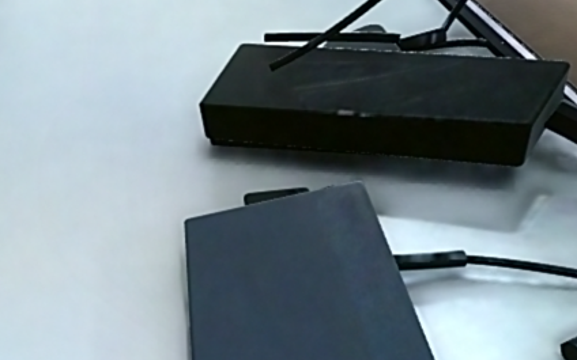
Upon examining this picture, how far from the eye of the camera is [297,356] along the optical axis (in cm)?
29.2

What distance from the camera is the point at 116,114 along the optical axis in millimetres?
529

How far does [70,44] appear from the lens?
64.7cm

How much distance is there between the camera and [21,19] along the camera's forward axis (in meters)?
0.716

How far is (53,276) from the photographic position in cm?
38.5

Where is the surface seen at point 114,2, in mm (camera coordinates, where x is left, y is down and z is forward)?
(204, -209, 714)

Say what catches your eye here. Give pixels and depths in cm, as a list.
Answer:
- big adapter [482,114]: 39.2 cm

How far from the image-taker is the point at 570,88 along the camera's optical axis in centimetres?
47.6

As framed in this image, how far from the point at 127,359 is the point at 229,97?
0.196m

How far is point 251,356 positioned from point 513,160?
0.198 m

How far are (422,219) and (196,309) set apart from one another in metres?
0.156

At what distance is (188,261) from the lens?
1.126 feet

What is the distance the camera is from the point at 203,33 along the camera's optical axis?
2.048ft

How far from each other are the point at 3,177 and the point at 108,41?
0.729 ft

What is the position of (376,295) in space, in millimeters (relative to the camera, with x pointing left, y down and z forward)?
(-40, 57, 318)
